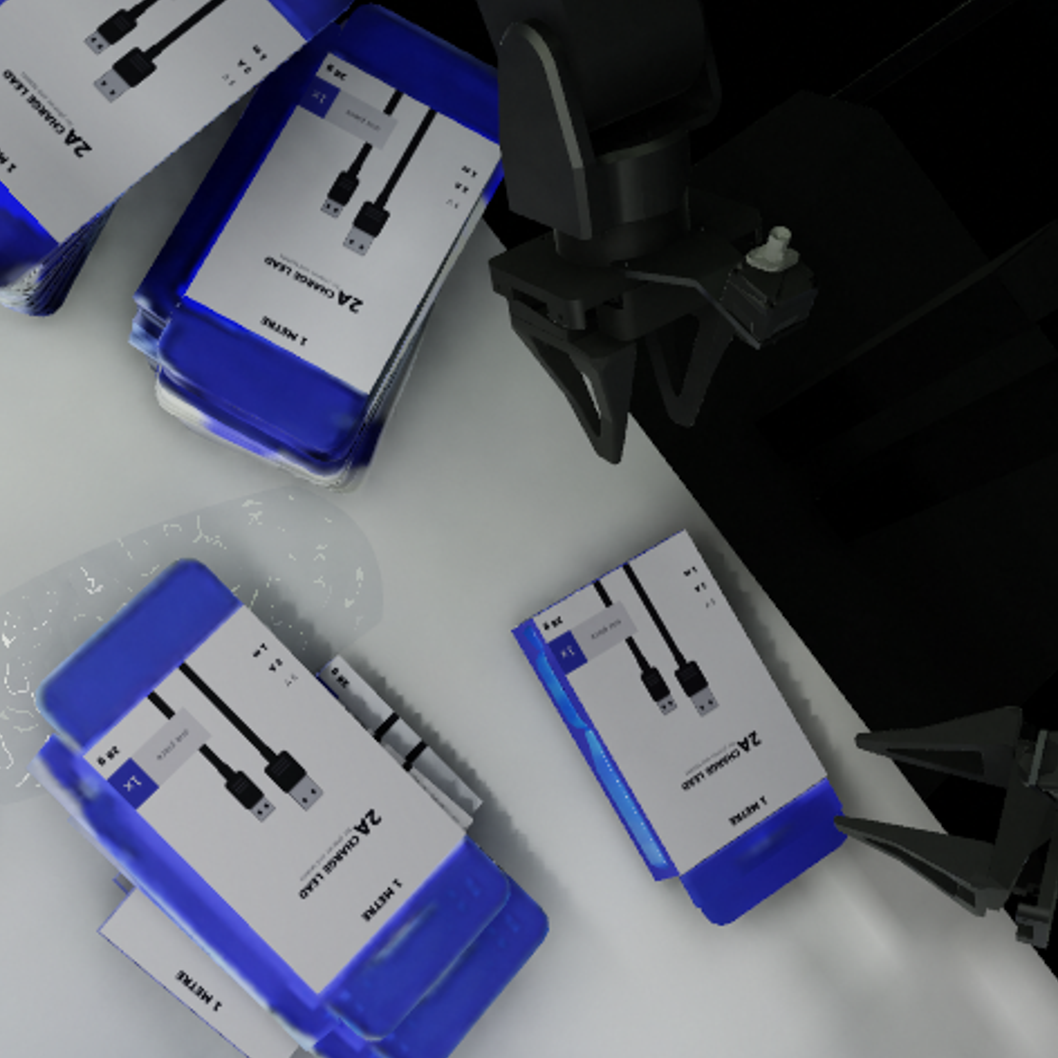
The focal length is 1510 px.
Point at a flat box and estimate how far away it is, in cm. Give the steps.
Location: (258, 843)
Endpoints: (88, 639), (431, 988)
Apparent span = sqrt((431 - 88)**2 + (988 - 639)**2) = 489 px
True span ~ 22.4 cm
Depth = focal length * true span / apparent span = 1510 * 22.4 / 489 = 69.2 cm
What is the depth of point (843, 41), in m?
1.844
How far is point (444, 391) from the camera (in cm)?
79.9
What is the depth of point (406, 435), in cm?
78.9
